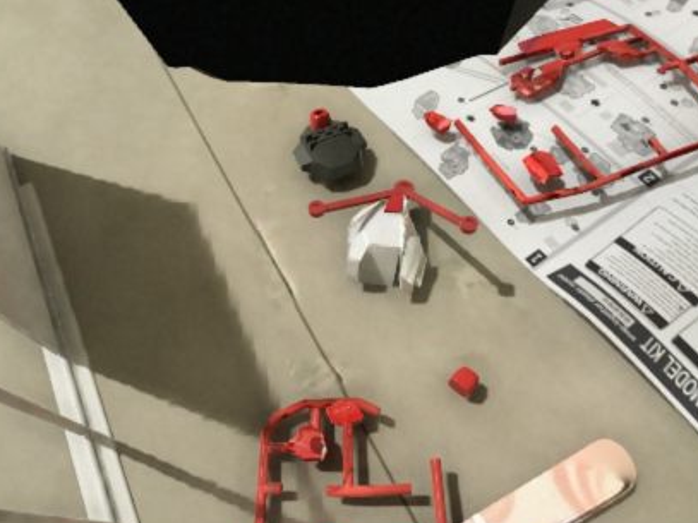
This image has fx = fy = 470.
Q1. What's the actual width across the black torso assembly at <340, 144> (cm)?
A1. 2.5

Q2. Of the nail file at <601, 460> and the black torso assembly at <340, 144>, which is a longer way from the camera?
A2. black torso assembly

